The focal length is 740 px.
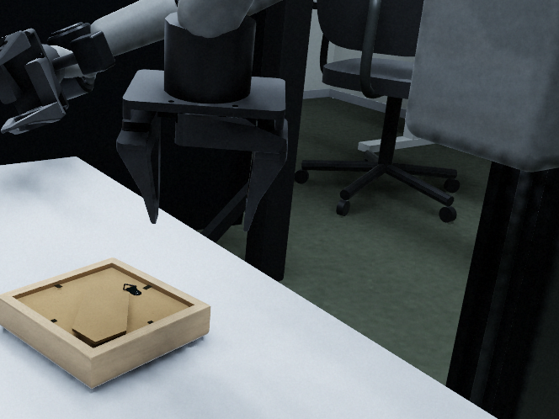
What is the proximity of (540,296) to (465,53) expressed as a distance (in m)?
0.299

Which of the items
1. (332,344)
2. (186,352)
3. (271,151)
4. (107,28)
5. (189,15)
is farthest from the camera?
(107,28)

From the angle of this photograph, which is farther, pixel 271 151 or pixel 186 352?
pixel 186 352

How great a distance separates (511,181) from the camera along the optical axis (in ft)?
2.879

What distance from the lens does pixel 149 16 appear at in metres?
0.978

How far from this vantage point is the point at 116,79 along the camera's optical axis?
181.5 cm

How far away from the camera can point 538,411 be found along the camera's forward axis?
3.090 ft

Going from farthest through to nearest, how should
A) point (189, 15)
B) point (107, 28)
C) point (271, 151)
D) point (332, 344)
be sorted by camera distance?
point (107, 28)
point (332, 344)
point (271, 151)
point (189, 15)

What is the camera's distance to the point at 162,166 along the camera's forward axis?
1.987m

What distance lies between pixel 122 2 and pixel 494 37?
1229 mm

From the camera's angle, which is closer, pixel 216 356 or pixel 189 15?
pixel 189 15

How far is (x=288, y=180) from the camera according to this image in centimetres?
198.9

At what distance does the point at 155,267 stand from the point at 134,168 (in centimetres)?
23.7

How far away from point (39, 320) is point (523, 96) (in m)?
0.466

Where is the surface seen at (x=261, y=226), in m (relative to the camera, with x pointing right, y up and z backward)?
(-0.051, -0.046, -2.001)

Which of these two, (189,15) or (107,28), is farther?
(107,28)

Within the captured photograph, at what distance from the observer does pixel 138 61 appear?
1.826 metres

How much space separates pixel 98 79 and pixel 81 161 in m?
0.848

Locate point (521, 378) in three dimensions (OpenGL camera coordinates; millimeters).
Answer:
(277, -196, -903)

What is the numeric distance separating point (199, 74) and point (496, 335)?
59.8cm

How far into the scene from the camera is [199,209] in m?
2.119

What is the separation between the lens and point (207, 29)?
17.11 inches

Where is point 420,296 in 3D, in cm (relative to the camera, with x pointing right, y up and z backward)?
(38.1, -24.0, -210.2)
